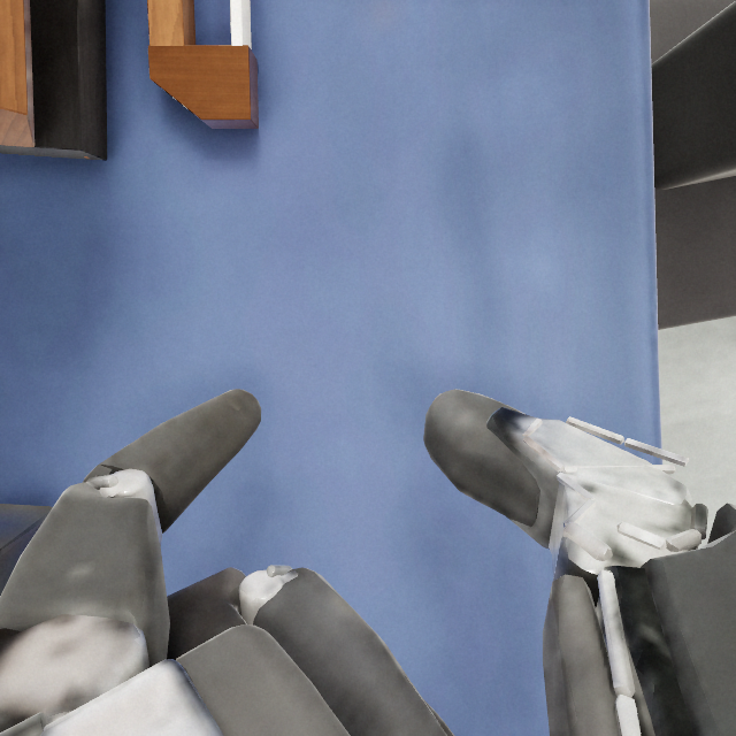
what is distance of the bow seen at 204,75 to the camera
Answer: 14.4 cm
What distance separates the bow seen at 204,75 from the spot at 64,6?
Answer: 3.6 cm
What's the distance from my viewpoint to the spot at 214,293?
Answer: 16.4 cm
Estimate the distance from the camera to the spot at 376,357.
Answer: 16.6 cm
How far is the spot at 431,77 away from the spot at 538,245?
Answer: 5.5 cm
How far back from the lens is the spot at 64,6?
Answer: 13.8 cm
